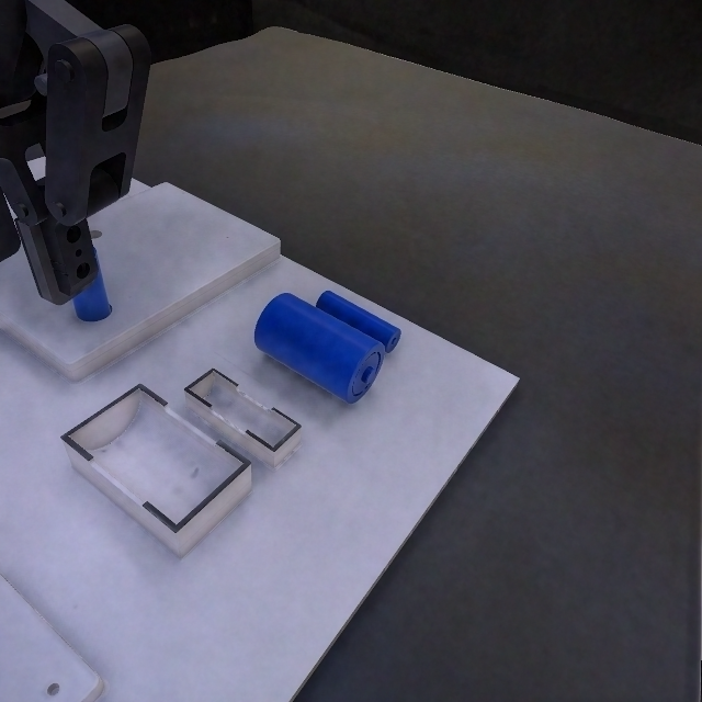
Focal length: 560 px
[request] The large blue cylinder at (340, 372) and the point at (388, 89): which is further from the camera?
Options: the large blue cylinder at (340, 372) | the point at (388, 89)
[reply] the point at (388, 89)
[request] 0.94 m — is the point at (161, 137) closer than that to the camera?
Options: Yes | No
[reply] Yes
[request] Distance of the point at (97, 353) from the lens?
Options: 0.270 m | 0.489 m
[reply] 0.270 m
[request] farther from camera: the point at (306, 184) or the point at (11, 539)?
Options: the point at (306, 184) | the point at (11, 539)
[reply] the point at (306, 184)
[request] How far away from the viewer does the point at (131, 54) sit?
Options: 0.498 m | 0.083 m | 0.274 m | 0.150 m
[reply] 0.150 m
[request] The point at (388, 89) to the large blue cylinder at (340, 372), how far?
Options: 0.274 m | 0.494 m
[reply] 0.494 m
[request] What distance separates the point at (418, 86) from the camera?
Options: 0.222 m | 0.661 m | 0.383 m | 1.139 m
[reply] 0.661 m
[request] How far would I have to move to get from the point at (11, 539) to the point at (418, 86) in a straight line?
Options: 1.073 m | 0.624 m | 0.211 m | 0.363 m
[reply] 0.624 m
